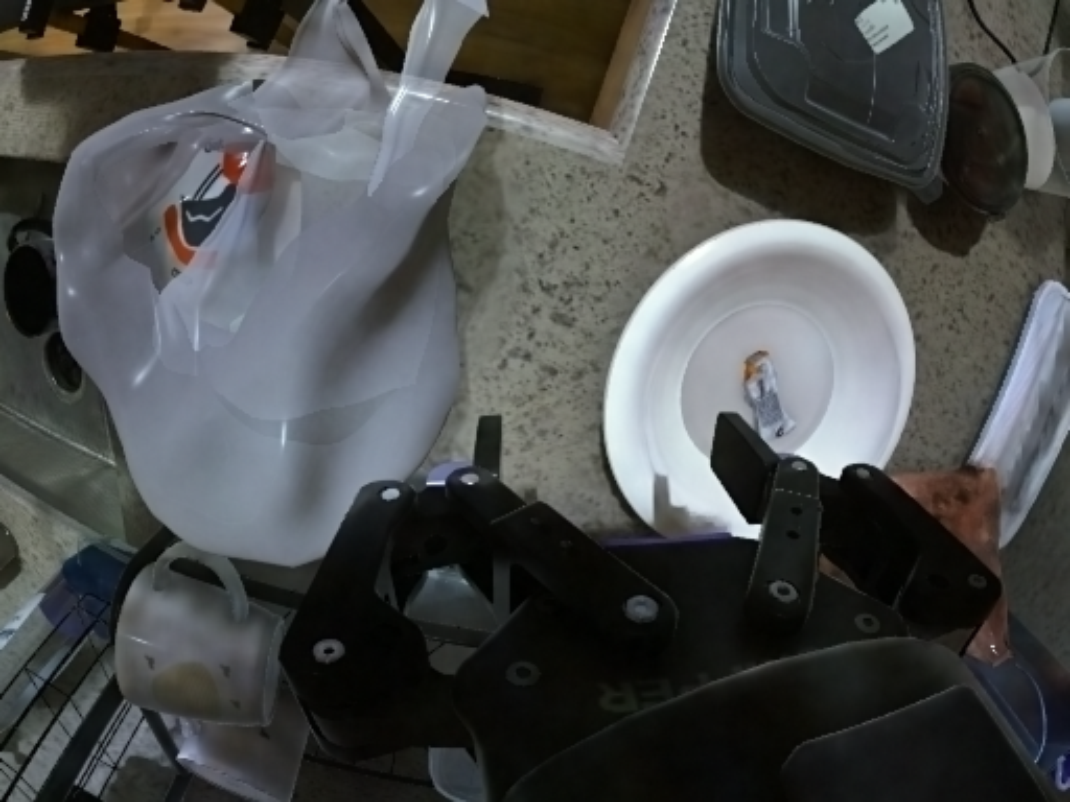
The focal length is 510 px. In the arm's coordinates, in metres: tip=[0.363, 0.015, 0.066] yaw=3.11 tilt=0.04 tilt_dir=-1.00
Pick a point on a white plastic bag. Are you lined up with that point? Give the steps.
White plastic bag: at (318, 331)
Where the gripper would land: (570, 335)
Gap right in the image ≈ -0.121 m
Gap up in the image ≈ 0.025 m
Image right, in the arm's axes = (cos(yaw), sin(yaw)) = (cos(3.11), sin(3.11)) = (-1.000, 0.032)
Image up, in the arm's axes = (-sin(yaw), cos(yaw)) = (-0.032, -1.000)
Move = gap right × image right + gap up × image up = -0.121 × (-1.000, 0.032) + 0.025 × (-0.032, -1.000) = (0.120, -0.029) m
Goal = tip + move = (0.363, 0.015) + (0.120, -0.029) = (0.483, -0.014) m
Distance to move = √(0.120² + (-0.029)²) = 0.123 m
Lined up (within 0.02 m)? 0.123 ≥ 0.02, so no
